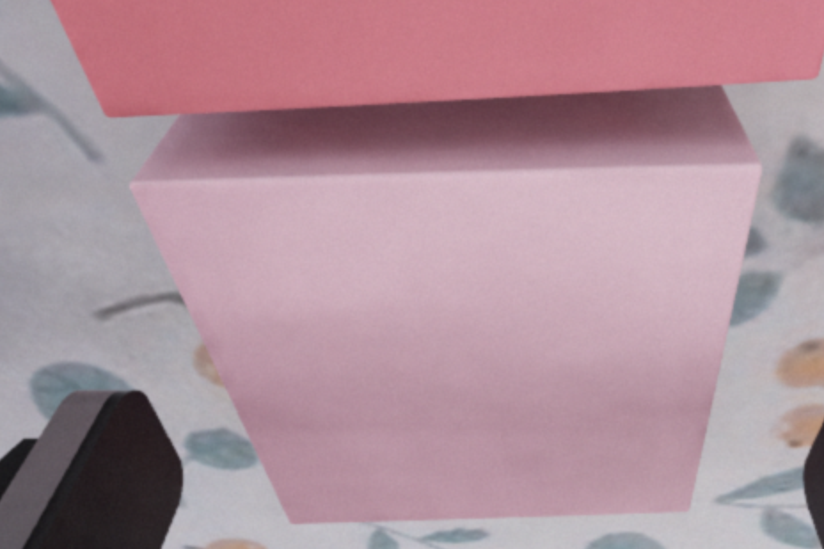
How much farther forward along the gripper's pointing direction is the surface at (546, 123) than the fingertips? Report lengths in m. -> about 0.012 m
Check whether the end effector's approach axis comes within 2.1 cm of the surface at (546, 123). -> no
